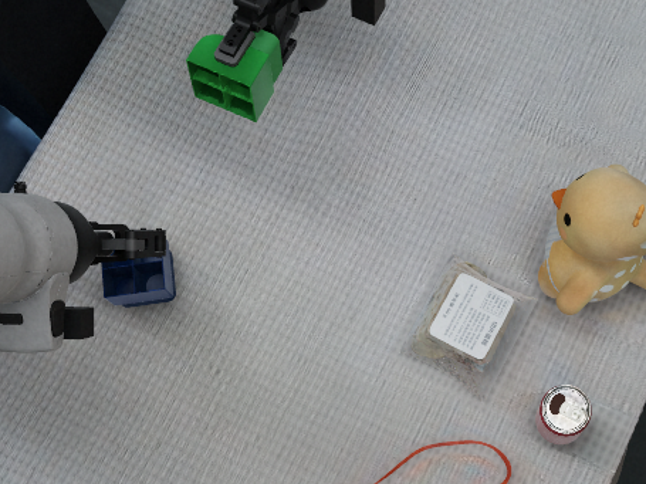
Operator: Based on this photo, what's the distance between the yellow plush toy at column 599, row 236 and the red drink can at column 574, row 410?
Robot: 18.0 centimetres.
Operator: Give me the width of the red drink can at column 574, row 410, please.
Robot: 5.0 centimetres.
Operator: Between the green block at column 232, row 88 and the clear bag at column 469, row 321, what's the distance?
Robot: 34.2 centimetres.
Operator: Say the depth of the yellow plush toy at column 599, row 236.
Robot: 113.5 centimetres.
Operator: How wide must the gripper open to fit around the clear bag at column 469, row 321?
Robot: 10.5 centimetres.
